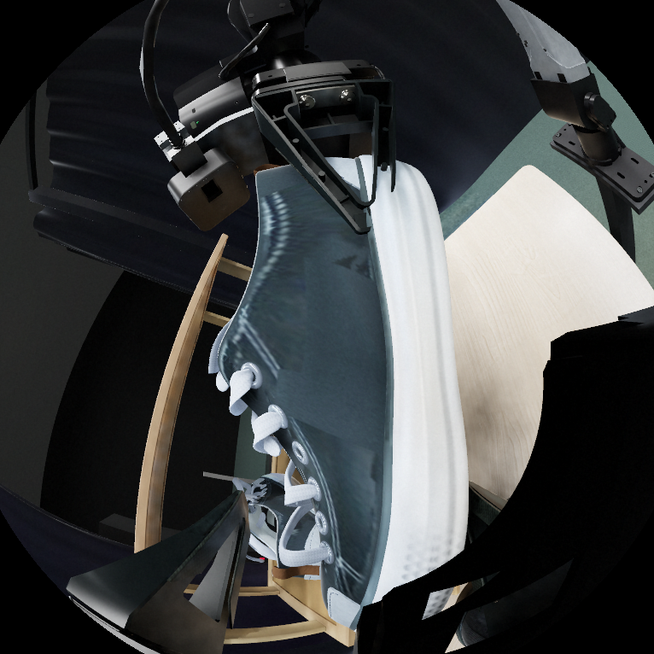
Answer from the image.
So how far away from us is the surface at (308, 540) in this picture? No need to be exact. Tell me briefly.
6 inches or so.
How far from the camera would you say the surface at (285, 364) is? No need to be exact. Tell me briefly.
Roughly 3 inches.
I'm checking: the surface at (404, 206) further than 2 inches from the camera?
yep
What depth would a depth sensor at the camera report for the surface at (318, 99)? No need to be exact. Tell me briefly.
About 3 inches.
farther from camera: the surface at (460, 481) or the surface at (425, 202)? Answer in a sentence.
The more distant is the surface at (425, 202).
